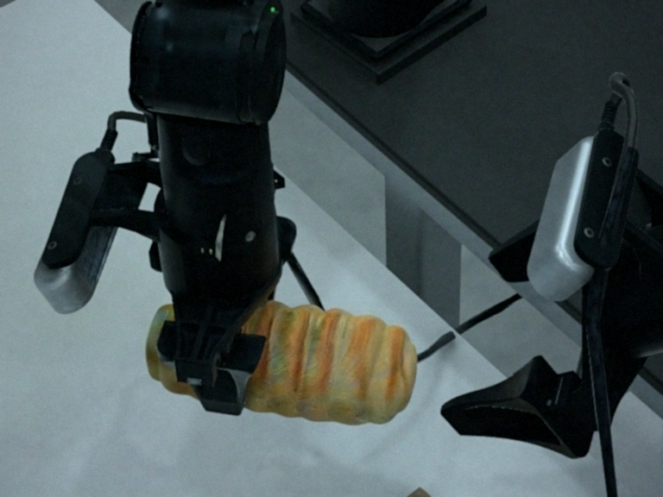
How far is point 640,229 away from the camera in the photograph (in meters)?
0.919

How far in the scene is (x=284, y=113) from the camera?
251.6 cm

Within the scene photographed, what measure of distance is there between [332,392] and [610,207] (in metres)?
0.229

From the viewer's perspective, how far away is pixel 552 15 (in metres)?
1.385

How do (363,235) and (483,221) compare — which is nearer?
(483,221)

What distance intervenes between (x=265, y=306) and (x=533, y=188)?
251mm

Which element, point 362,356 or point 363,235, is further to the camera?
point 363,235

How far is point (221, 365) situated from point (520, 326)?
4.164 feet

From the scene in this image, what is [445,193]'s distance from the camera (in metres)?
1.271

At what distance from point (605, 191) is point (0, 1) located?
1883 mm

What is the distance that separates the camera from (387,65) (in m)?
1.340

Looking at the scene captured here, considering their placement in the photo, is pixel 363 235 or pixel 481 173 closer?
pixel 481 173

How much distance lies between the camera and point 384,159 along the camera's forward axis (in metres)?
1.340

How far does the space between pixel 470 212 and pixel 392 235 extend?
0.454 ft

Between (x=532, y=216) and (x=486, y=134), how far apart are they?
0.261 ft

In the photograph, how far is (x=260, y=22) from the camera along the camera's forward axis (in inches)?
35.91

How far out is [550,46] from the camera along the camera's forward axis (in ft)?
4.471

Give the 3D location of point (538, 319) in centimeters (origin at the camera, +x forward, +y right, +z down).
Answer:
(227.0, 23.8, 8.2)

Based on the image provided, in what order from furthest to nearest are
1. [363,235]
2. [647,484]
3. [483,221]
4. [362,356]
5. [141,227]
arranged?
[363,235], [647,484], [483,221], [362,356], [141,227]

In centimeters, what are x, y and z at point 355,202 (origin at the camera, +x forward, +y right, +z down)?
(240.6, 2.9, -5.6)

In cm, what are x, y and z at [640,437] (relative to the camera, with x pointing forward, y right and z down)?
(184.3, 29.0, 17.7)

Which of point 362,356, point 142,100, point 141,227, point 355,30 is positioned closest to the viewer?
point 142,100

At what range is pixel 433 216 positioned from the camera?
1322mm
